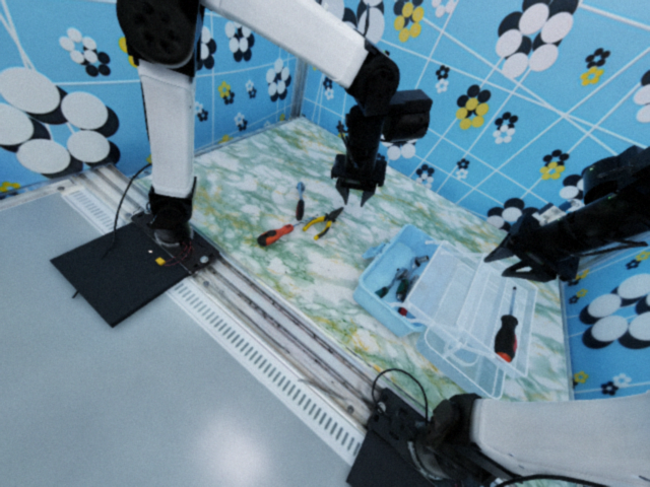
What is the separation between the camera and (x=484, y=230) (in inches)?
32.72

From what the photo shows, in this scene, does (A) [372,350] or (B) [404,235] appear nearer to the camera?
(A) [372,350]

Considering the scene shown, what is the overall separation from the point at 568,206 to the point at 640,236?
1.726 ft

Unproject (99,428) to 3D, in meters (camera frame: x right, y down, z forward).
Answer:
(-0.304, 0.249, 0.324)

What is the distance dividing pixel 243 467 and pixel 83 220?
1.827ft

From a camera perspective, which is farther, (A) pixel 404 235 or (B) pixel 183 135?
(A) pixel 404 235

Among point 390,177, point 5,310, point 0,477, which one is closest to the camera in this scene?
point 0,477

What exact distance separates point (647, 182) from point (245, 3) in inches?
17.91

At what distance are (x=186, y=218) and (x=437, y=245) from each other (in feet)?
1.893

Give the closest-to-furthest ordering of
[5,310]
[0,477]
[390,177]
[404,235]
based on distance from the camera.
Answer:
[0,477], [5,310], [404,235], [390,177]

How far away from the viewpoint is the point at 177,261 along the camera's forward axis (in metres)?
0.484

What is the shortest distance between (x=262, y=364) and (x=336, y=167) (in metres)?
0.382

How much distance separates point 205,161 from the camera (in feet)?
2.334

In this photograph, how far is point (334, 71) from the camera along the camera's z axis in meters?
0.305

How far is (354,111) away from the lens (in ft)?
1.260

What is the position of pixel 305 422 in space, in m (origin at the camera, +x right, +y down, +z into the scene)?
(-0.031, 0.283, 0.381)

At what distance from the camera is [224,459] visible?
0.334 m

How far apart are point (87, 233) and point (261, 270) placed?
1.155 feet

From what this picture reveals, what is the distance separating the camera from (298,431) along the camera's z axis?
1.219 ft

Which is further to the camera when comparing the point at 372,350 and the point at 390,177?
the point at 390,177

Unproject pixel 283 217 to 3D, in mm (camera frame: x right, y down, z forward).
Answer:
(-110, -69, 646)

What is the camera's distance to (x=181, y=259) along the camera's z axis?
1.586 feet

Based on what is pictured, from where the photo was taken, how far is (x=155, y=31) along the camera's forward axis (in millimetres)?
236
